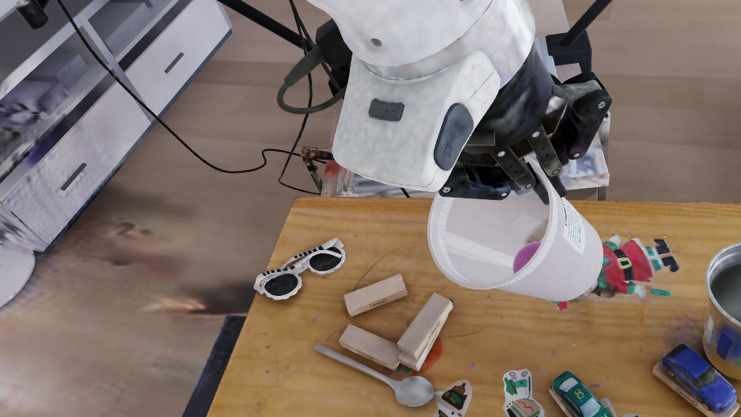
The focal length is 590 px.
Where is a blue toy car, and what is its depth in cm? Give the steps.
Location: (718, 390)
Opposite edges: (688, 391), (711, 366)
Apparent size = sqrt((711 - 688)^2 + (391 - 366)^2) = 34 px
Physical size: about 3.2 cm
Depth = focal length * physical size / apparent size = 590 * 3.2 / 34 = 55.5 cm
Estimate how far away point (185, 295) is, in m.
2.029
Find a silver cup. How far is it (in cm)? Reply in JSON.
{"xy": [739, 344], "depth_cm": 52.6}
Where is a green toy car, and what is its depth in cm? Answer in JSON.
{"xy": [575, 400], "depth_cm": 56.7}
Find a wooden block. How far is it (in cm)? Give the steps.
Location: (430, 323)
Opposite edges: (405, 352), (444, 297)
Apparent size = sqrt((444 - 405)^2 + (352 - 297)^2) = 67 px
Physical size: about 7.7 cm
Depth = focal length * physical size / apparent size = 590 * 7.7 / 67 = 67.8 cm
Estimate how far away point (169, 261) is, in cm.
215.2
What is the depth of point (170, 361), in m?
1.862
